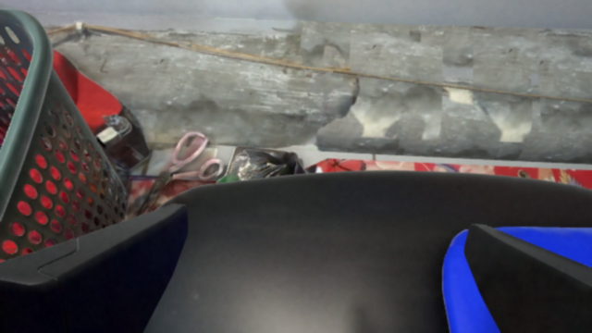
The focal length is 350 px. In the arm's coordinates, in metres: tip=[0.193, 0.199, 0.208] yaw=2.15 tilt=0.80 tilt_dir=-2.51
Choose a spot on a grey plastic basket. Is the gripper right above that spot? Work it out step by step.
Grey plastic basket: pixel (48, 90)
Going straight down, the gripper lands at: (316, 299)
Gap right in the image ~ -0.275 m
Gap up in the image ~ 0.184 m
Image right, in the arm's axes = (cos(yaw), sin(yaw)) = (cos(2.15), sin(2.15)) = (-0.547, 0.837)
Image up, in the arm's axes = (-sin(yaw), cos(yaw)) = (-0.837, -0.547)
Move = gap right * image right + gap up * image up = -0.275 * (-0.547, 0.837) + 0.184 * (-0.837, -0.547) = (-0.004, -0.331) m
New position = tip + move = (0.193, 0.199) + (-0.004, -0.331) = (0.189, -0.132) m
Distance to move = sqrt((-0.004)**2 + (-0.331)**2) = 0.331 m
Lined up (within 0.02 m)? 0.331 >= 0.02, so no
